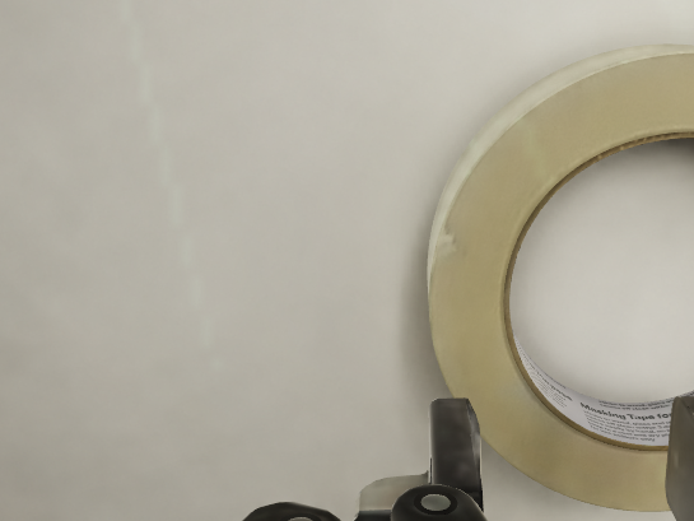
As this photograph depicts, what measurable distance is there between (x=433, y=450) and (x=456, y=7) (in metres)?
0.121

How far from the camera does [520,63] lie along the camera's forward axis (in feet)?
0.740

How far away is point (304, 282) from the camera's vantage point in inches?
9.65

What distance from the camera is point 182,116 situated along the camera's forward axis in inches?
9.23

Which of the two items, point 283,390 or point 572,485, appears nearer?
point 572,485

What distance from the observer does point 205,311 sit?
249mm

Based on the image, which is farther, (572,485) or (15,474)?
(15,474)

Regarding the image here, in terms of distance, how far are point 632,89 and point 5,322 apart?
17.5 centimetres

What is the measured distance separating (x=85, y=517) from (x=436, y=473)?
0.166m

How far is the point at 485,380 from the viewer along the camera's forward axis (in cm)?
22.3

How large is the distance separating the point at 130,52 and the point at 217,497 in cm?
12.7

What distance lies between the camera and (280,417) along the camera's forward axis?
0.843 ft

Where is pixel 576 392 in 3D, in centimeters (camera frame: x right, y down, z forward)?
(6.3, 3.7, 24.8)

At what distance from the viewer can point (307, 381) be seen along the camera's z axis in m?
0.253

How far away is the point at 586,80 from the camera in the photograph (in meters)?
0.201

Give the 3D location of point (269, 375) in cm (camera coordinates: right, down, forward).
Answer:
(-2.2, 3.2, 25.3)
